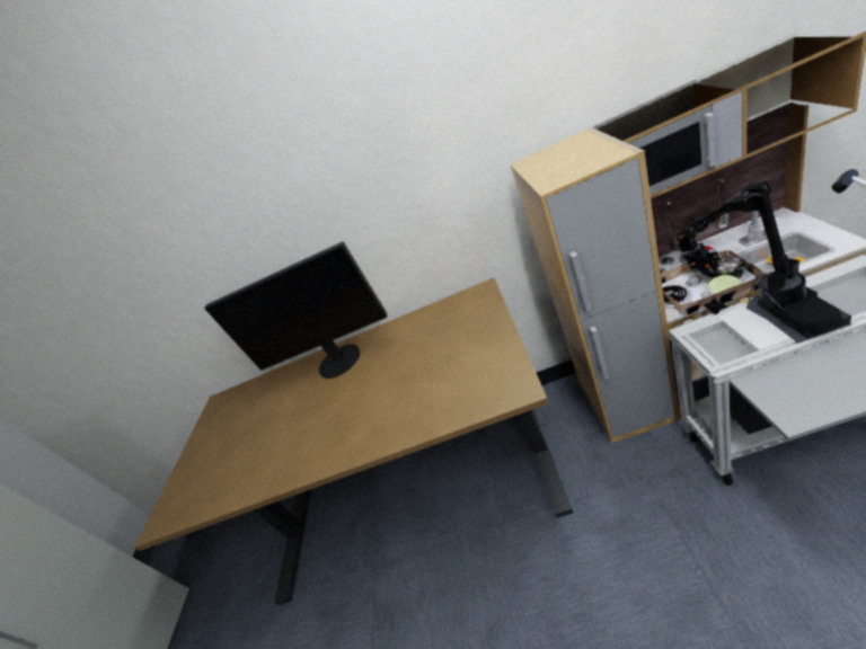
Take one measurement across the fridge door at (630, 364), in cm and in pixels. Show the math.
True span ≈ 26.3 cm
Edge pixels: (595, 375), (665, 355)
Apparent span = sqrt((665 - 595)^2 + (375 - 355)^2) = 73 px
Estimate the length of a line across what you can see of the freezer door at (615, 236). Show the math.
True span ≈ 26.5 cm
Edge pixels: (560, 252), (647, 228)
Apparent span = sqrt((647 - 560)^2 + (252 - 228)^2) = 90 px
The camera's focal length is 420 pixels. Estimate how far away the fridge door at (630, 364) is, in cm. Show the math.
Depth = focal length * true span / apparent span = 420 * 26.3 / 73 = 151.3 cm
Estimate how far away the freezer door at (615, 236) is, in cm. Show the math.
Depth = focal length * true span / apparent span = 420 * 26.5 / 90 = 123.7 cm
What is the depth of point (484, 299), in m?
1.739
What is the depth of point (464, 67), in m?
1.391
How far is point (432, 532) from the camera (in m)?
1.853
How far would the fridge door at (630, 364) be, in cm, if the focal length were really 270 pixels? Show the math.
Depth = focal length * true span / apparent span = 270 * 26.3 / 73 = 97.3 cm
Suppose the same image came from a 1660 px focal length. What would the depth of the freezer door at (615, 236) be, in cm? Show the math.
Depth = focal length * true span / apparent span = 1660 * 26.5 / 90 = 488.8 cm
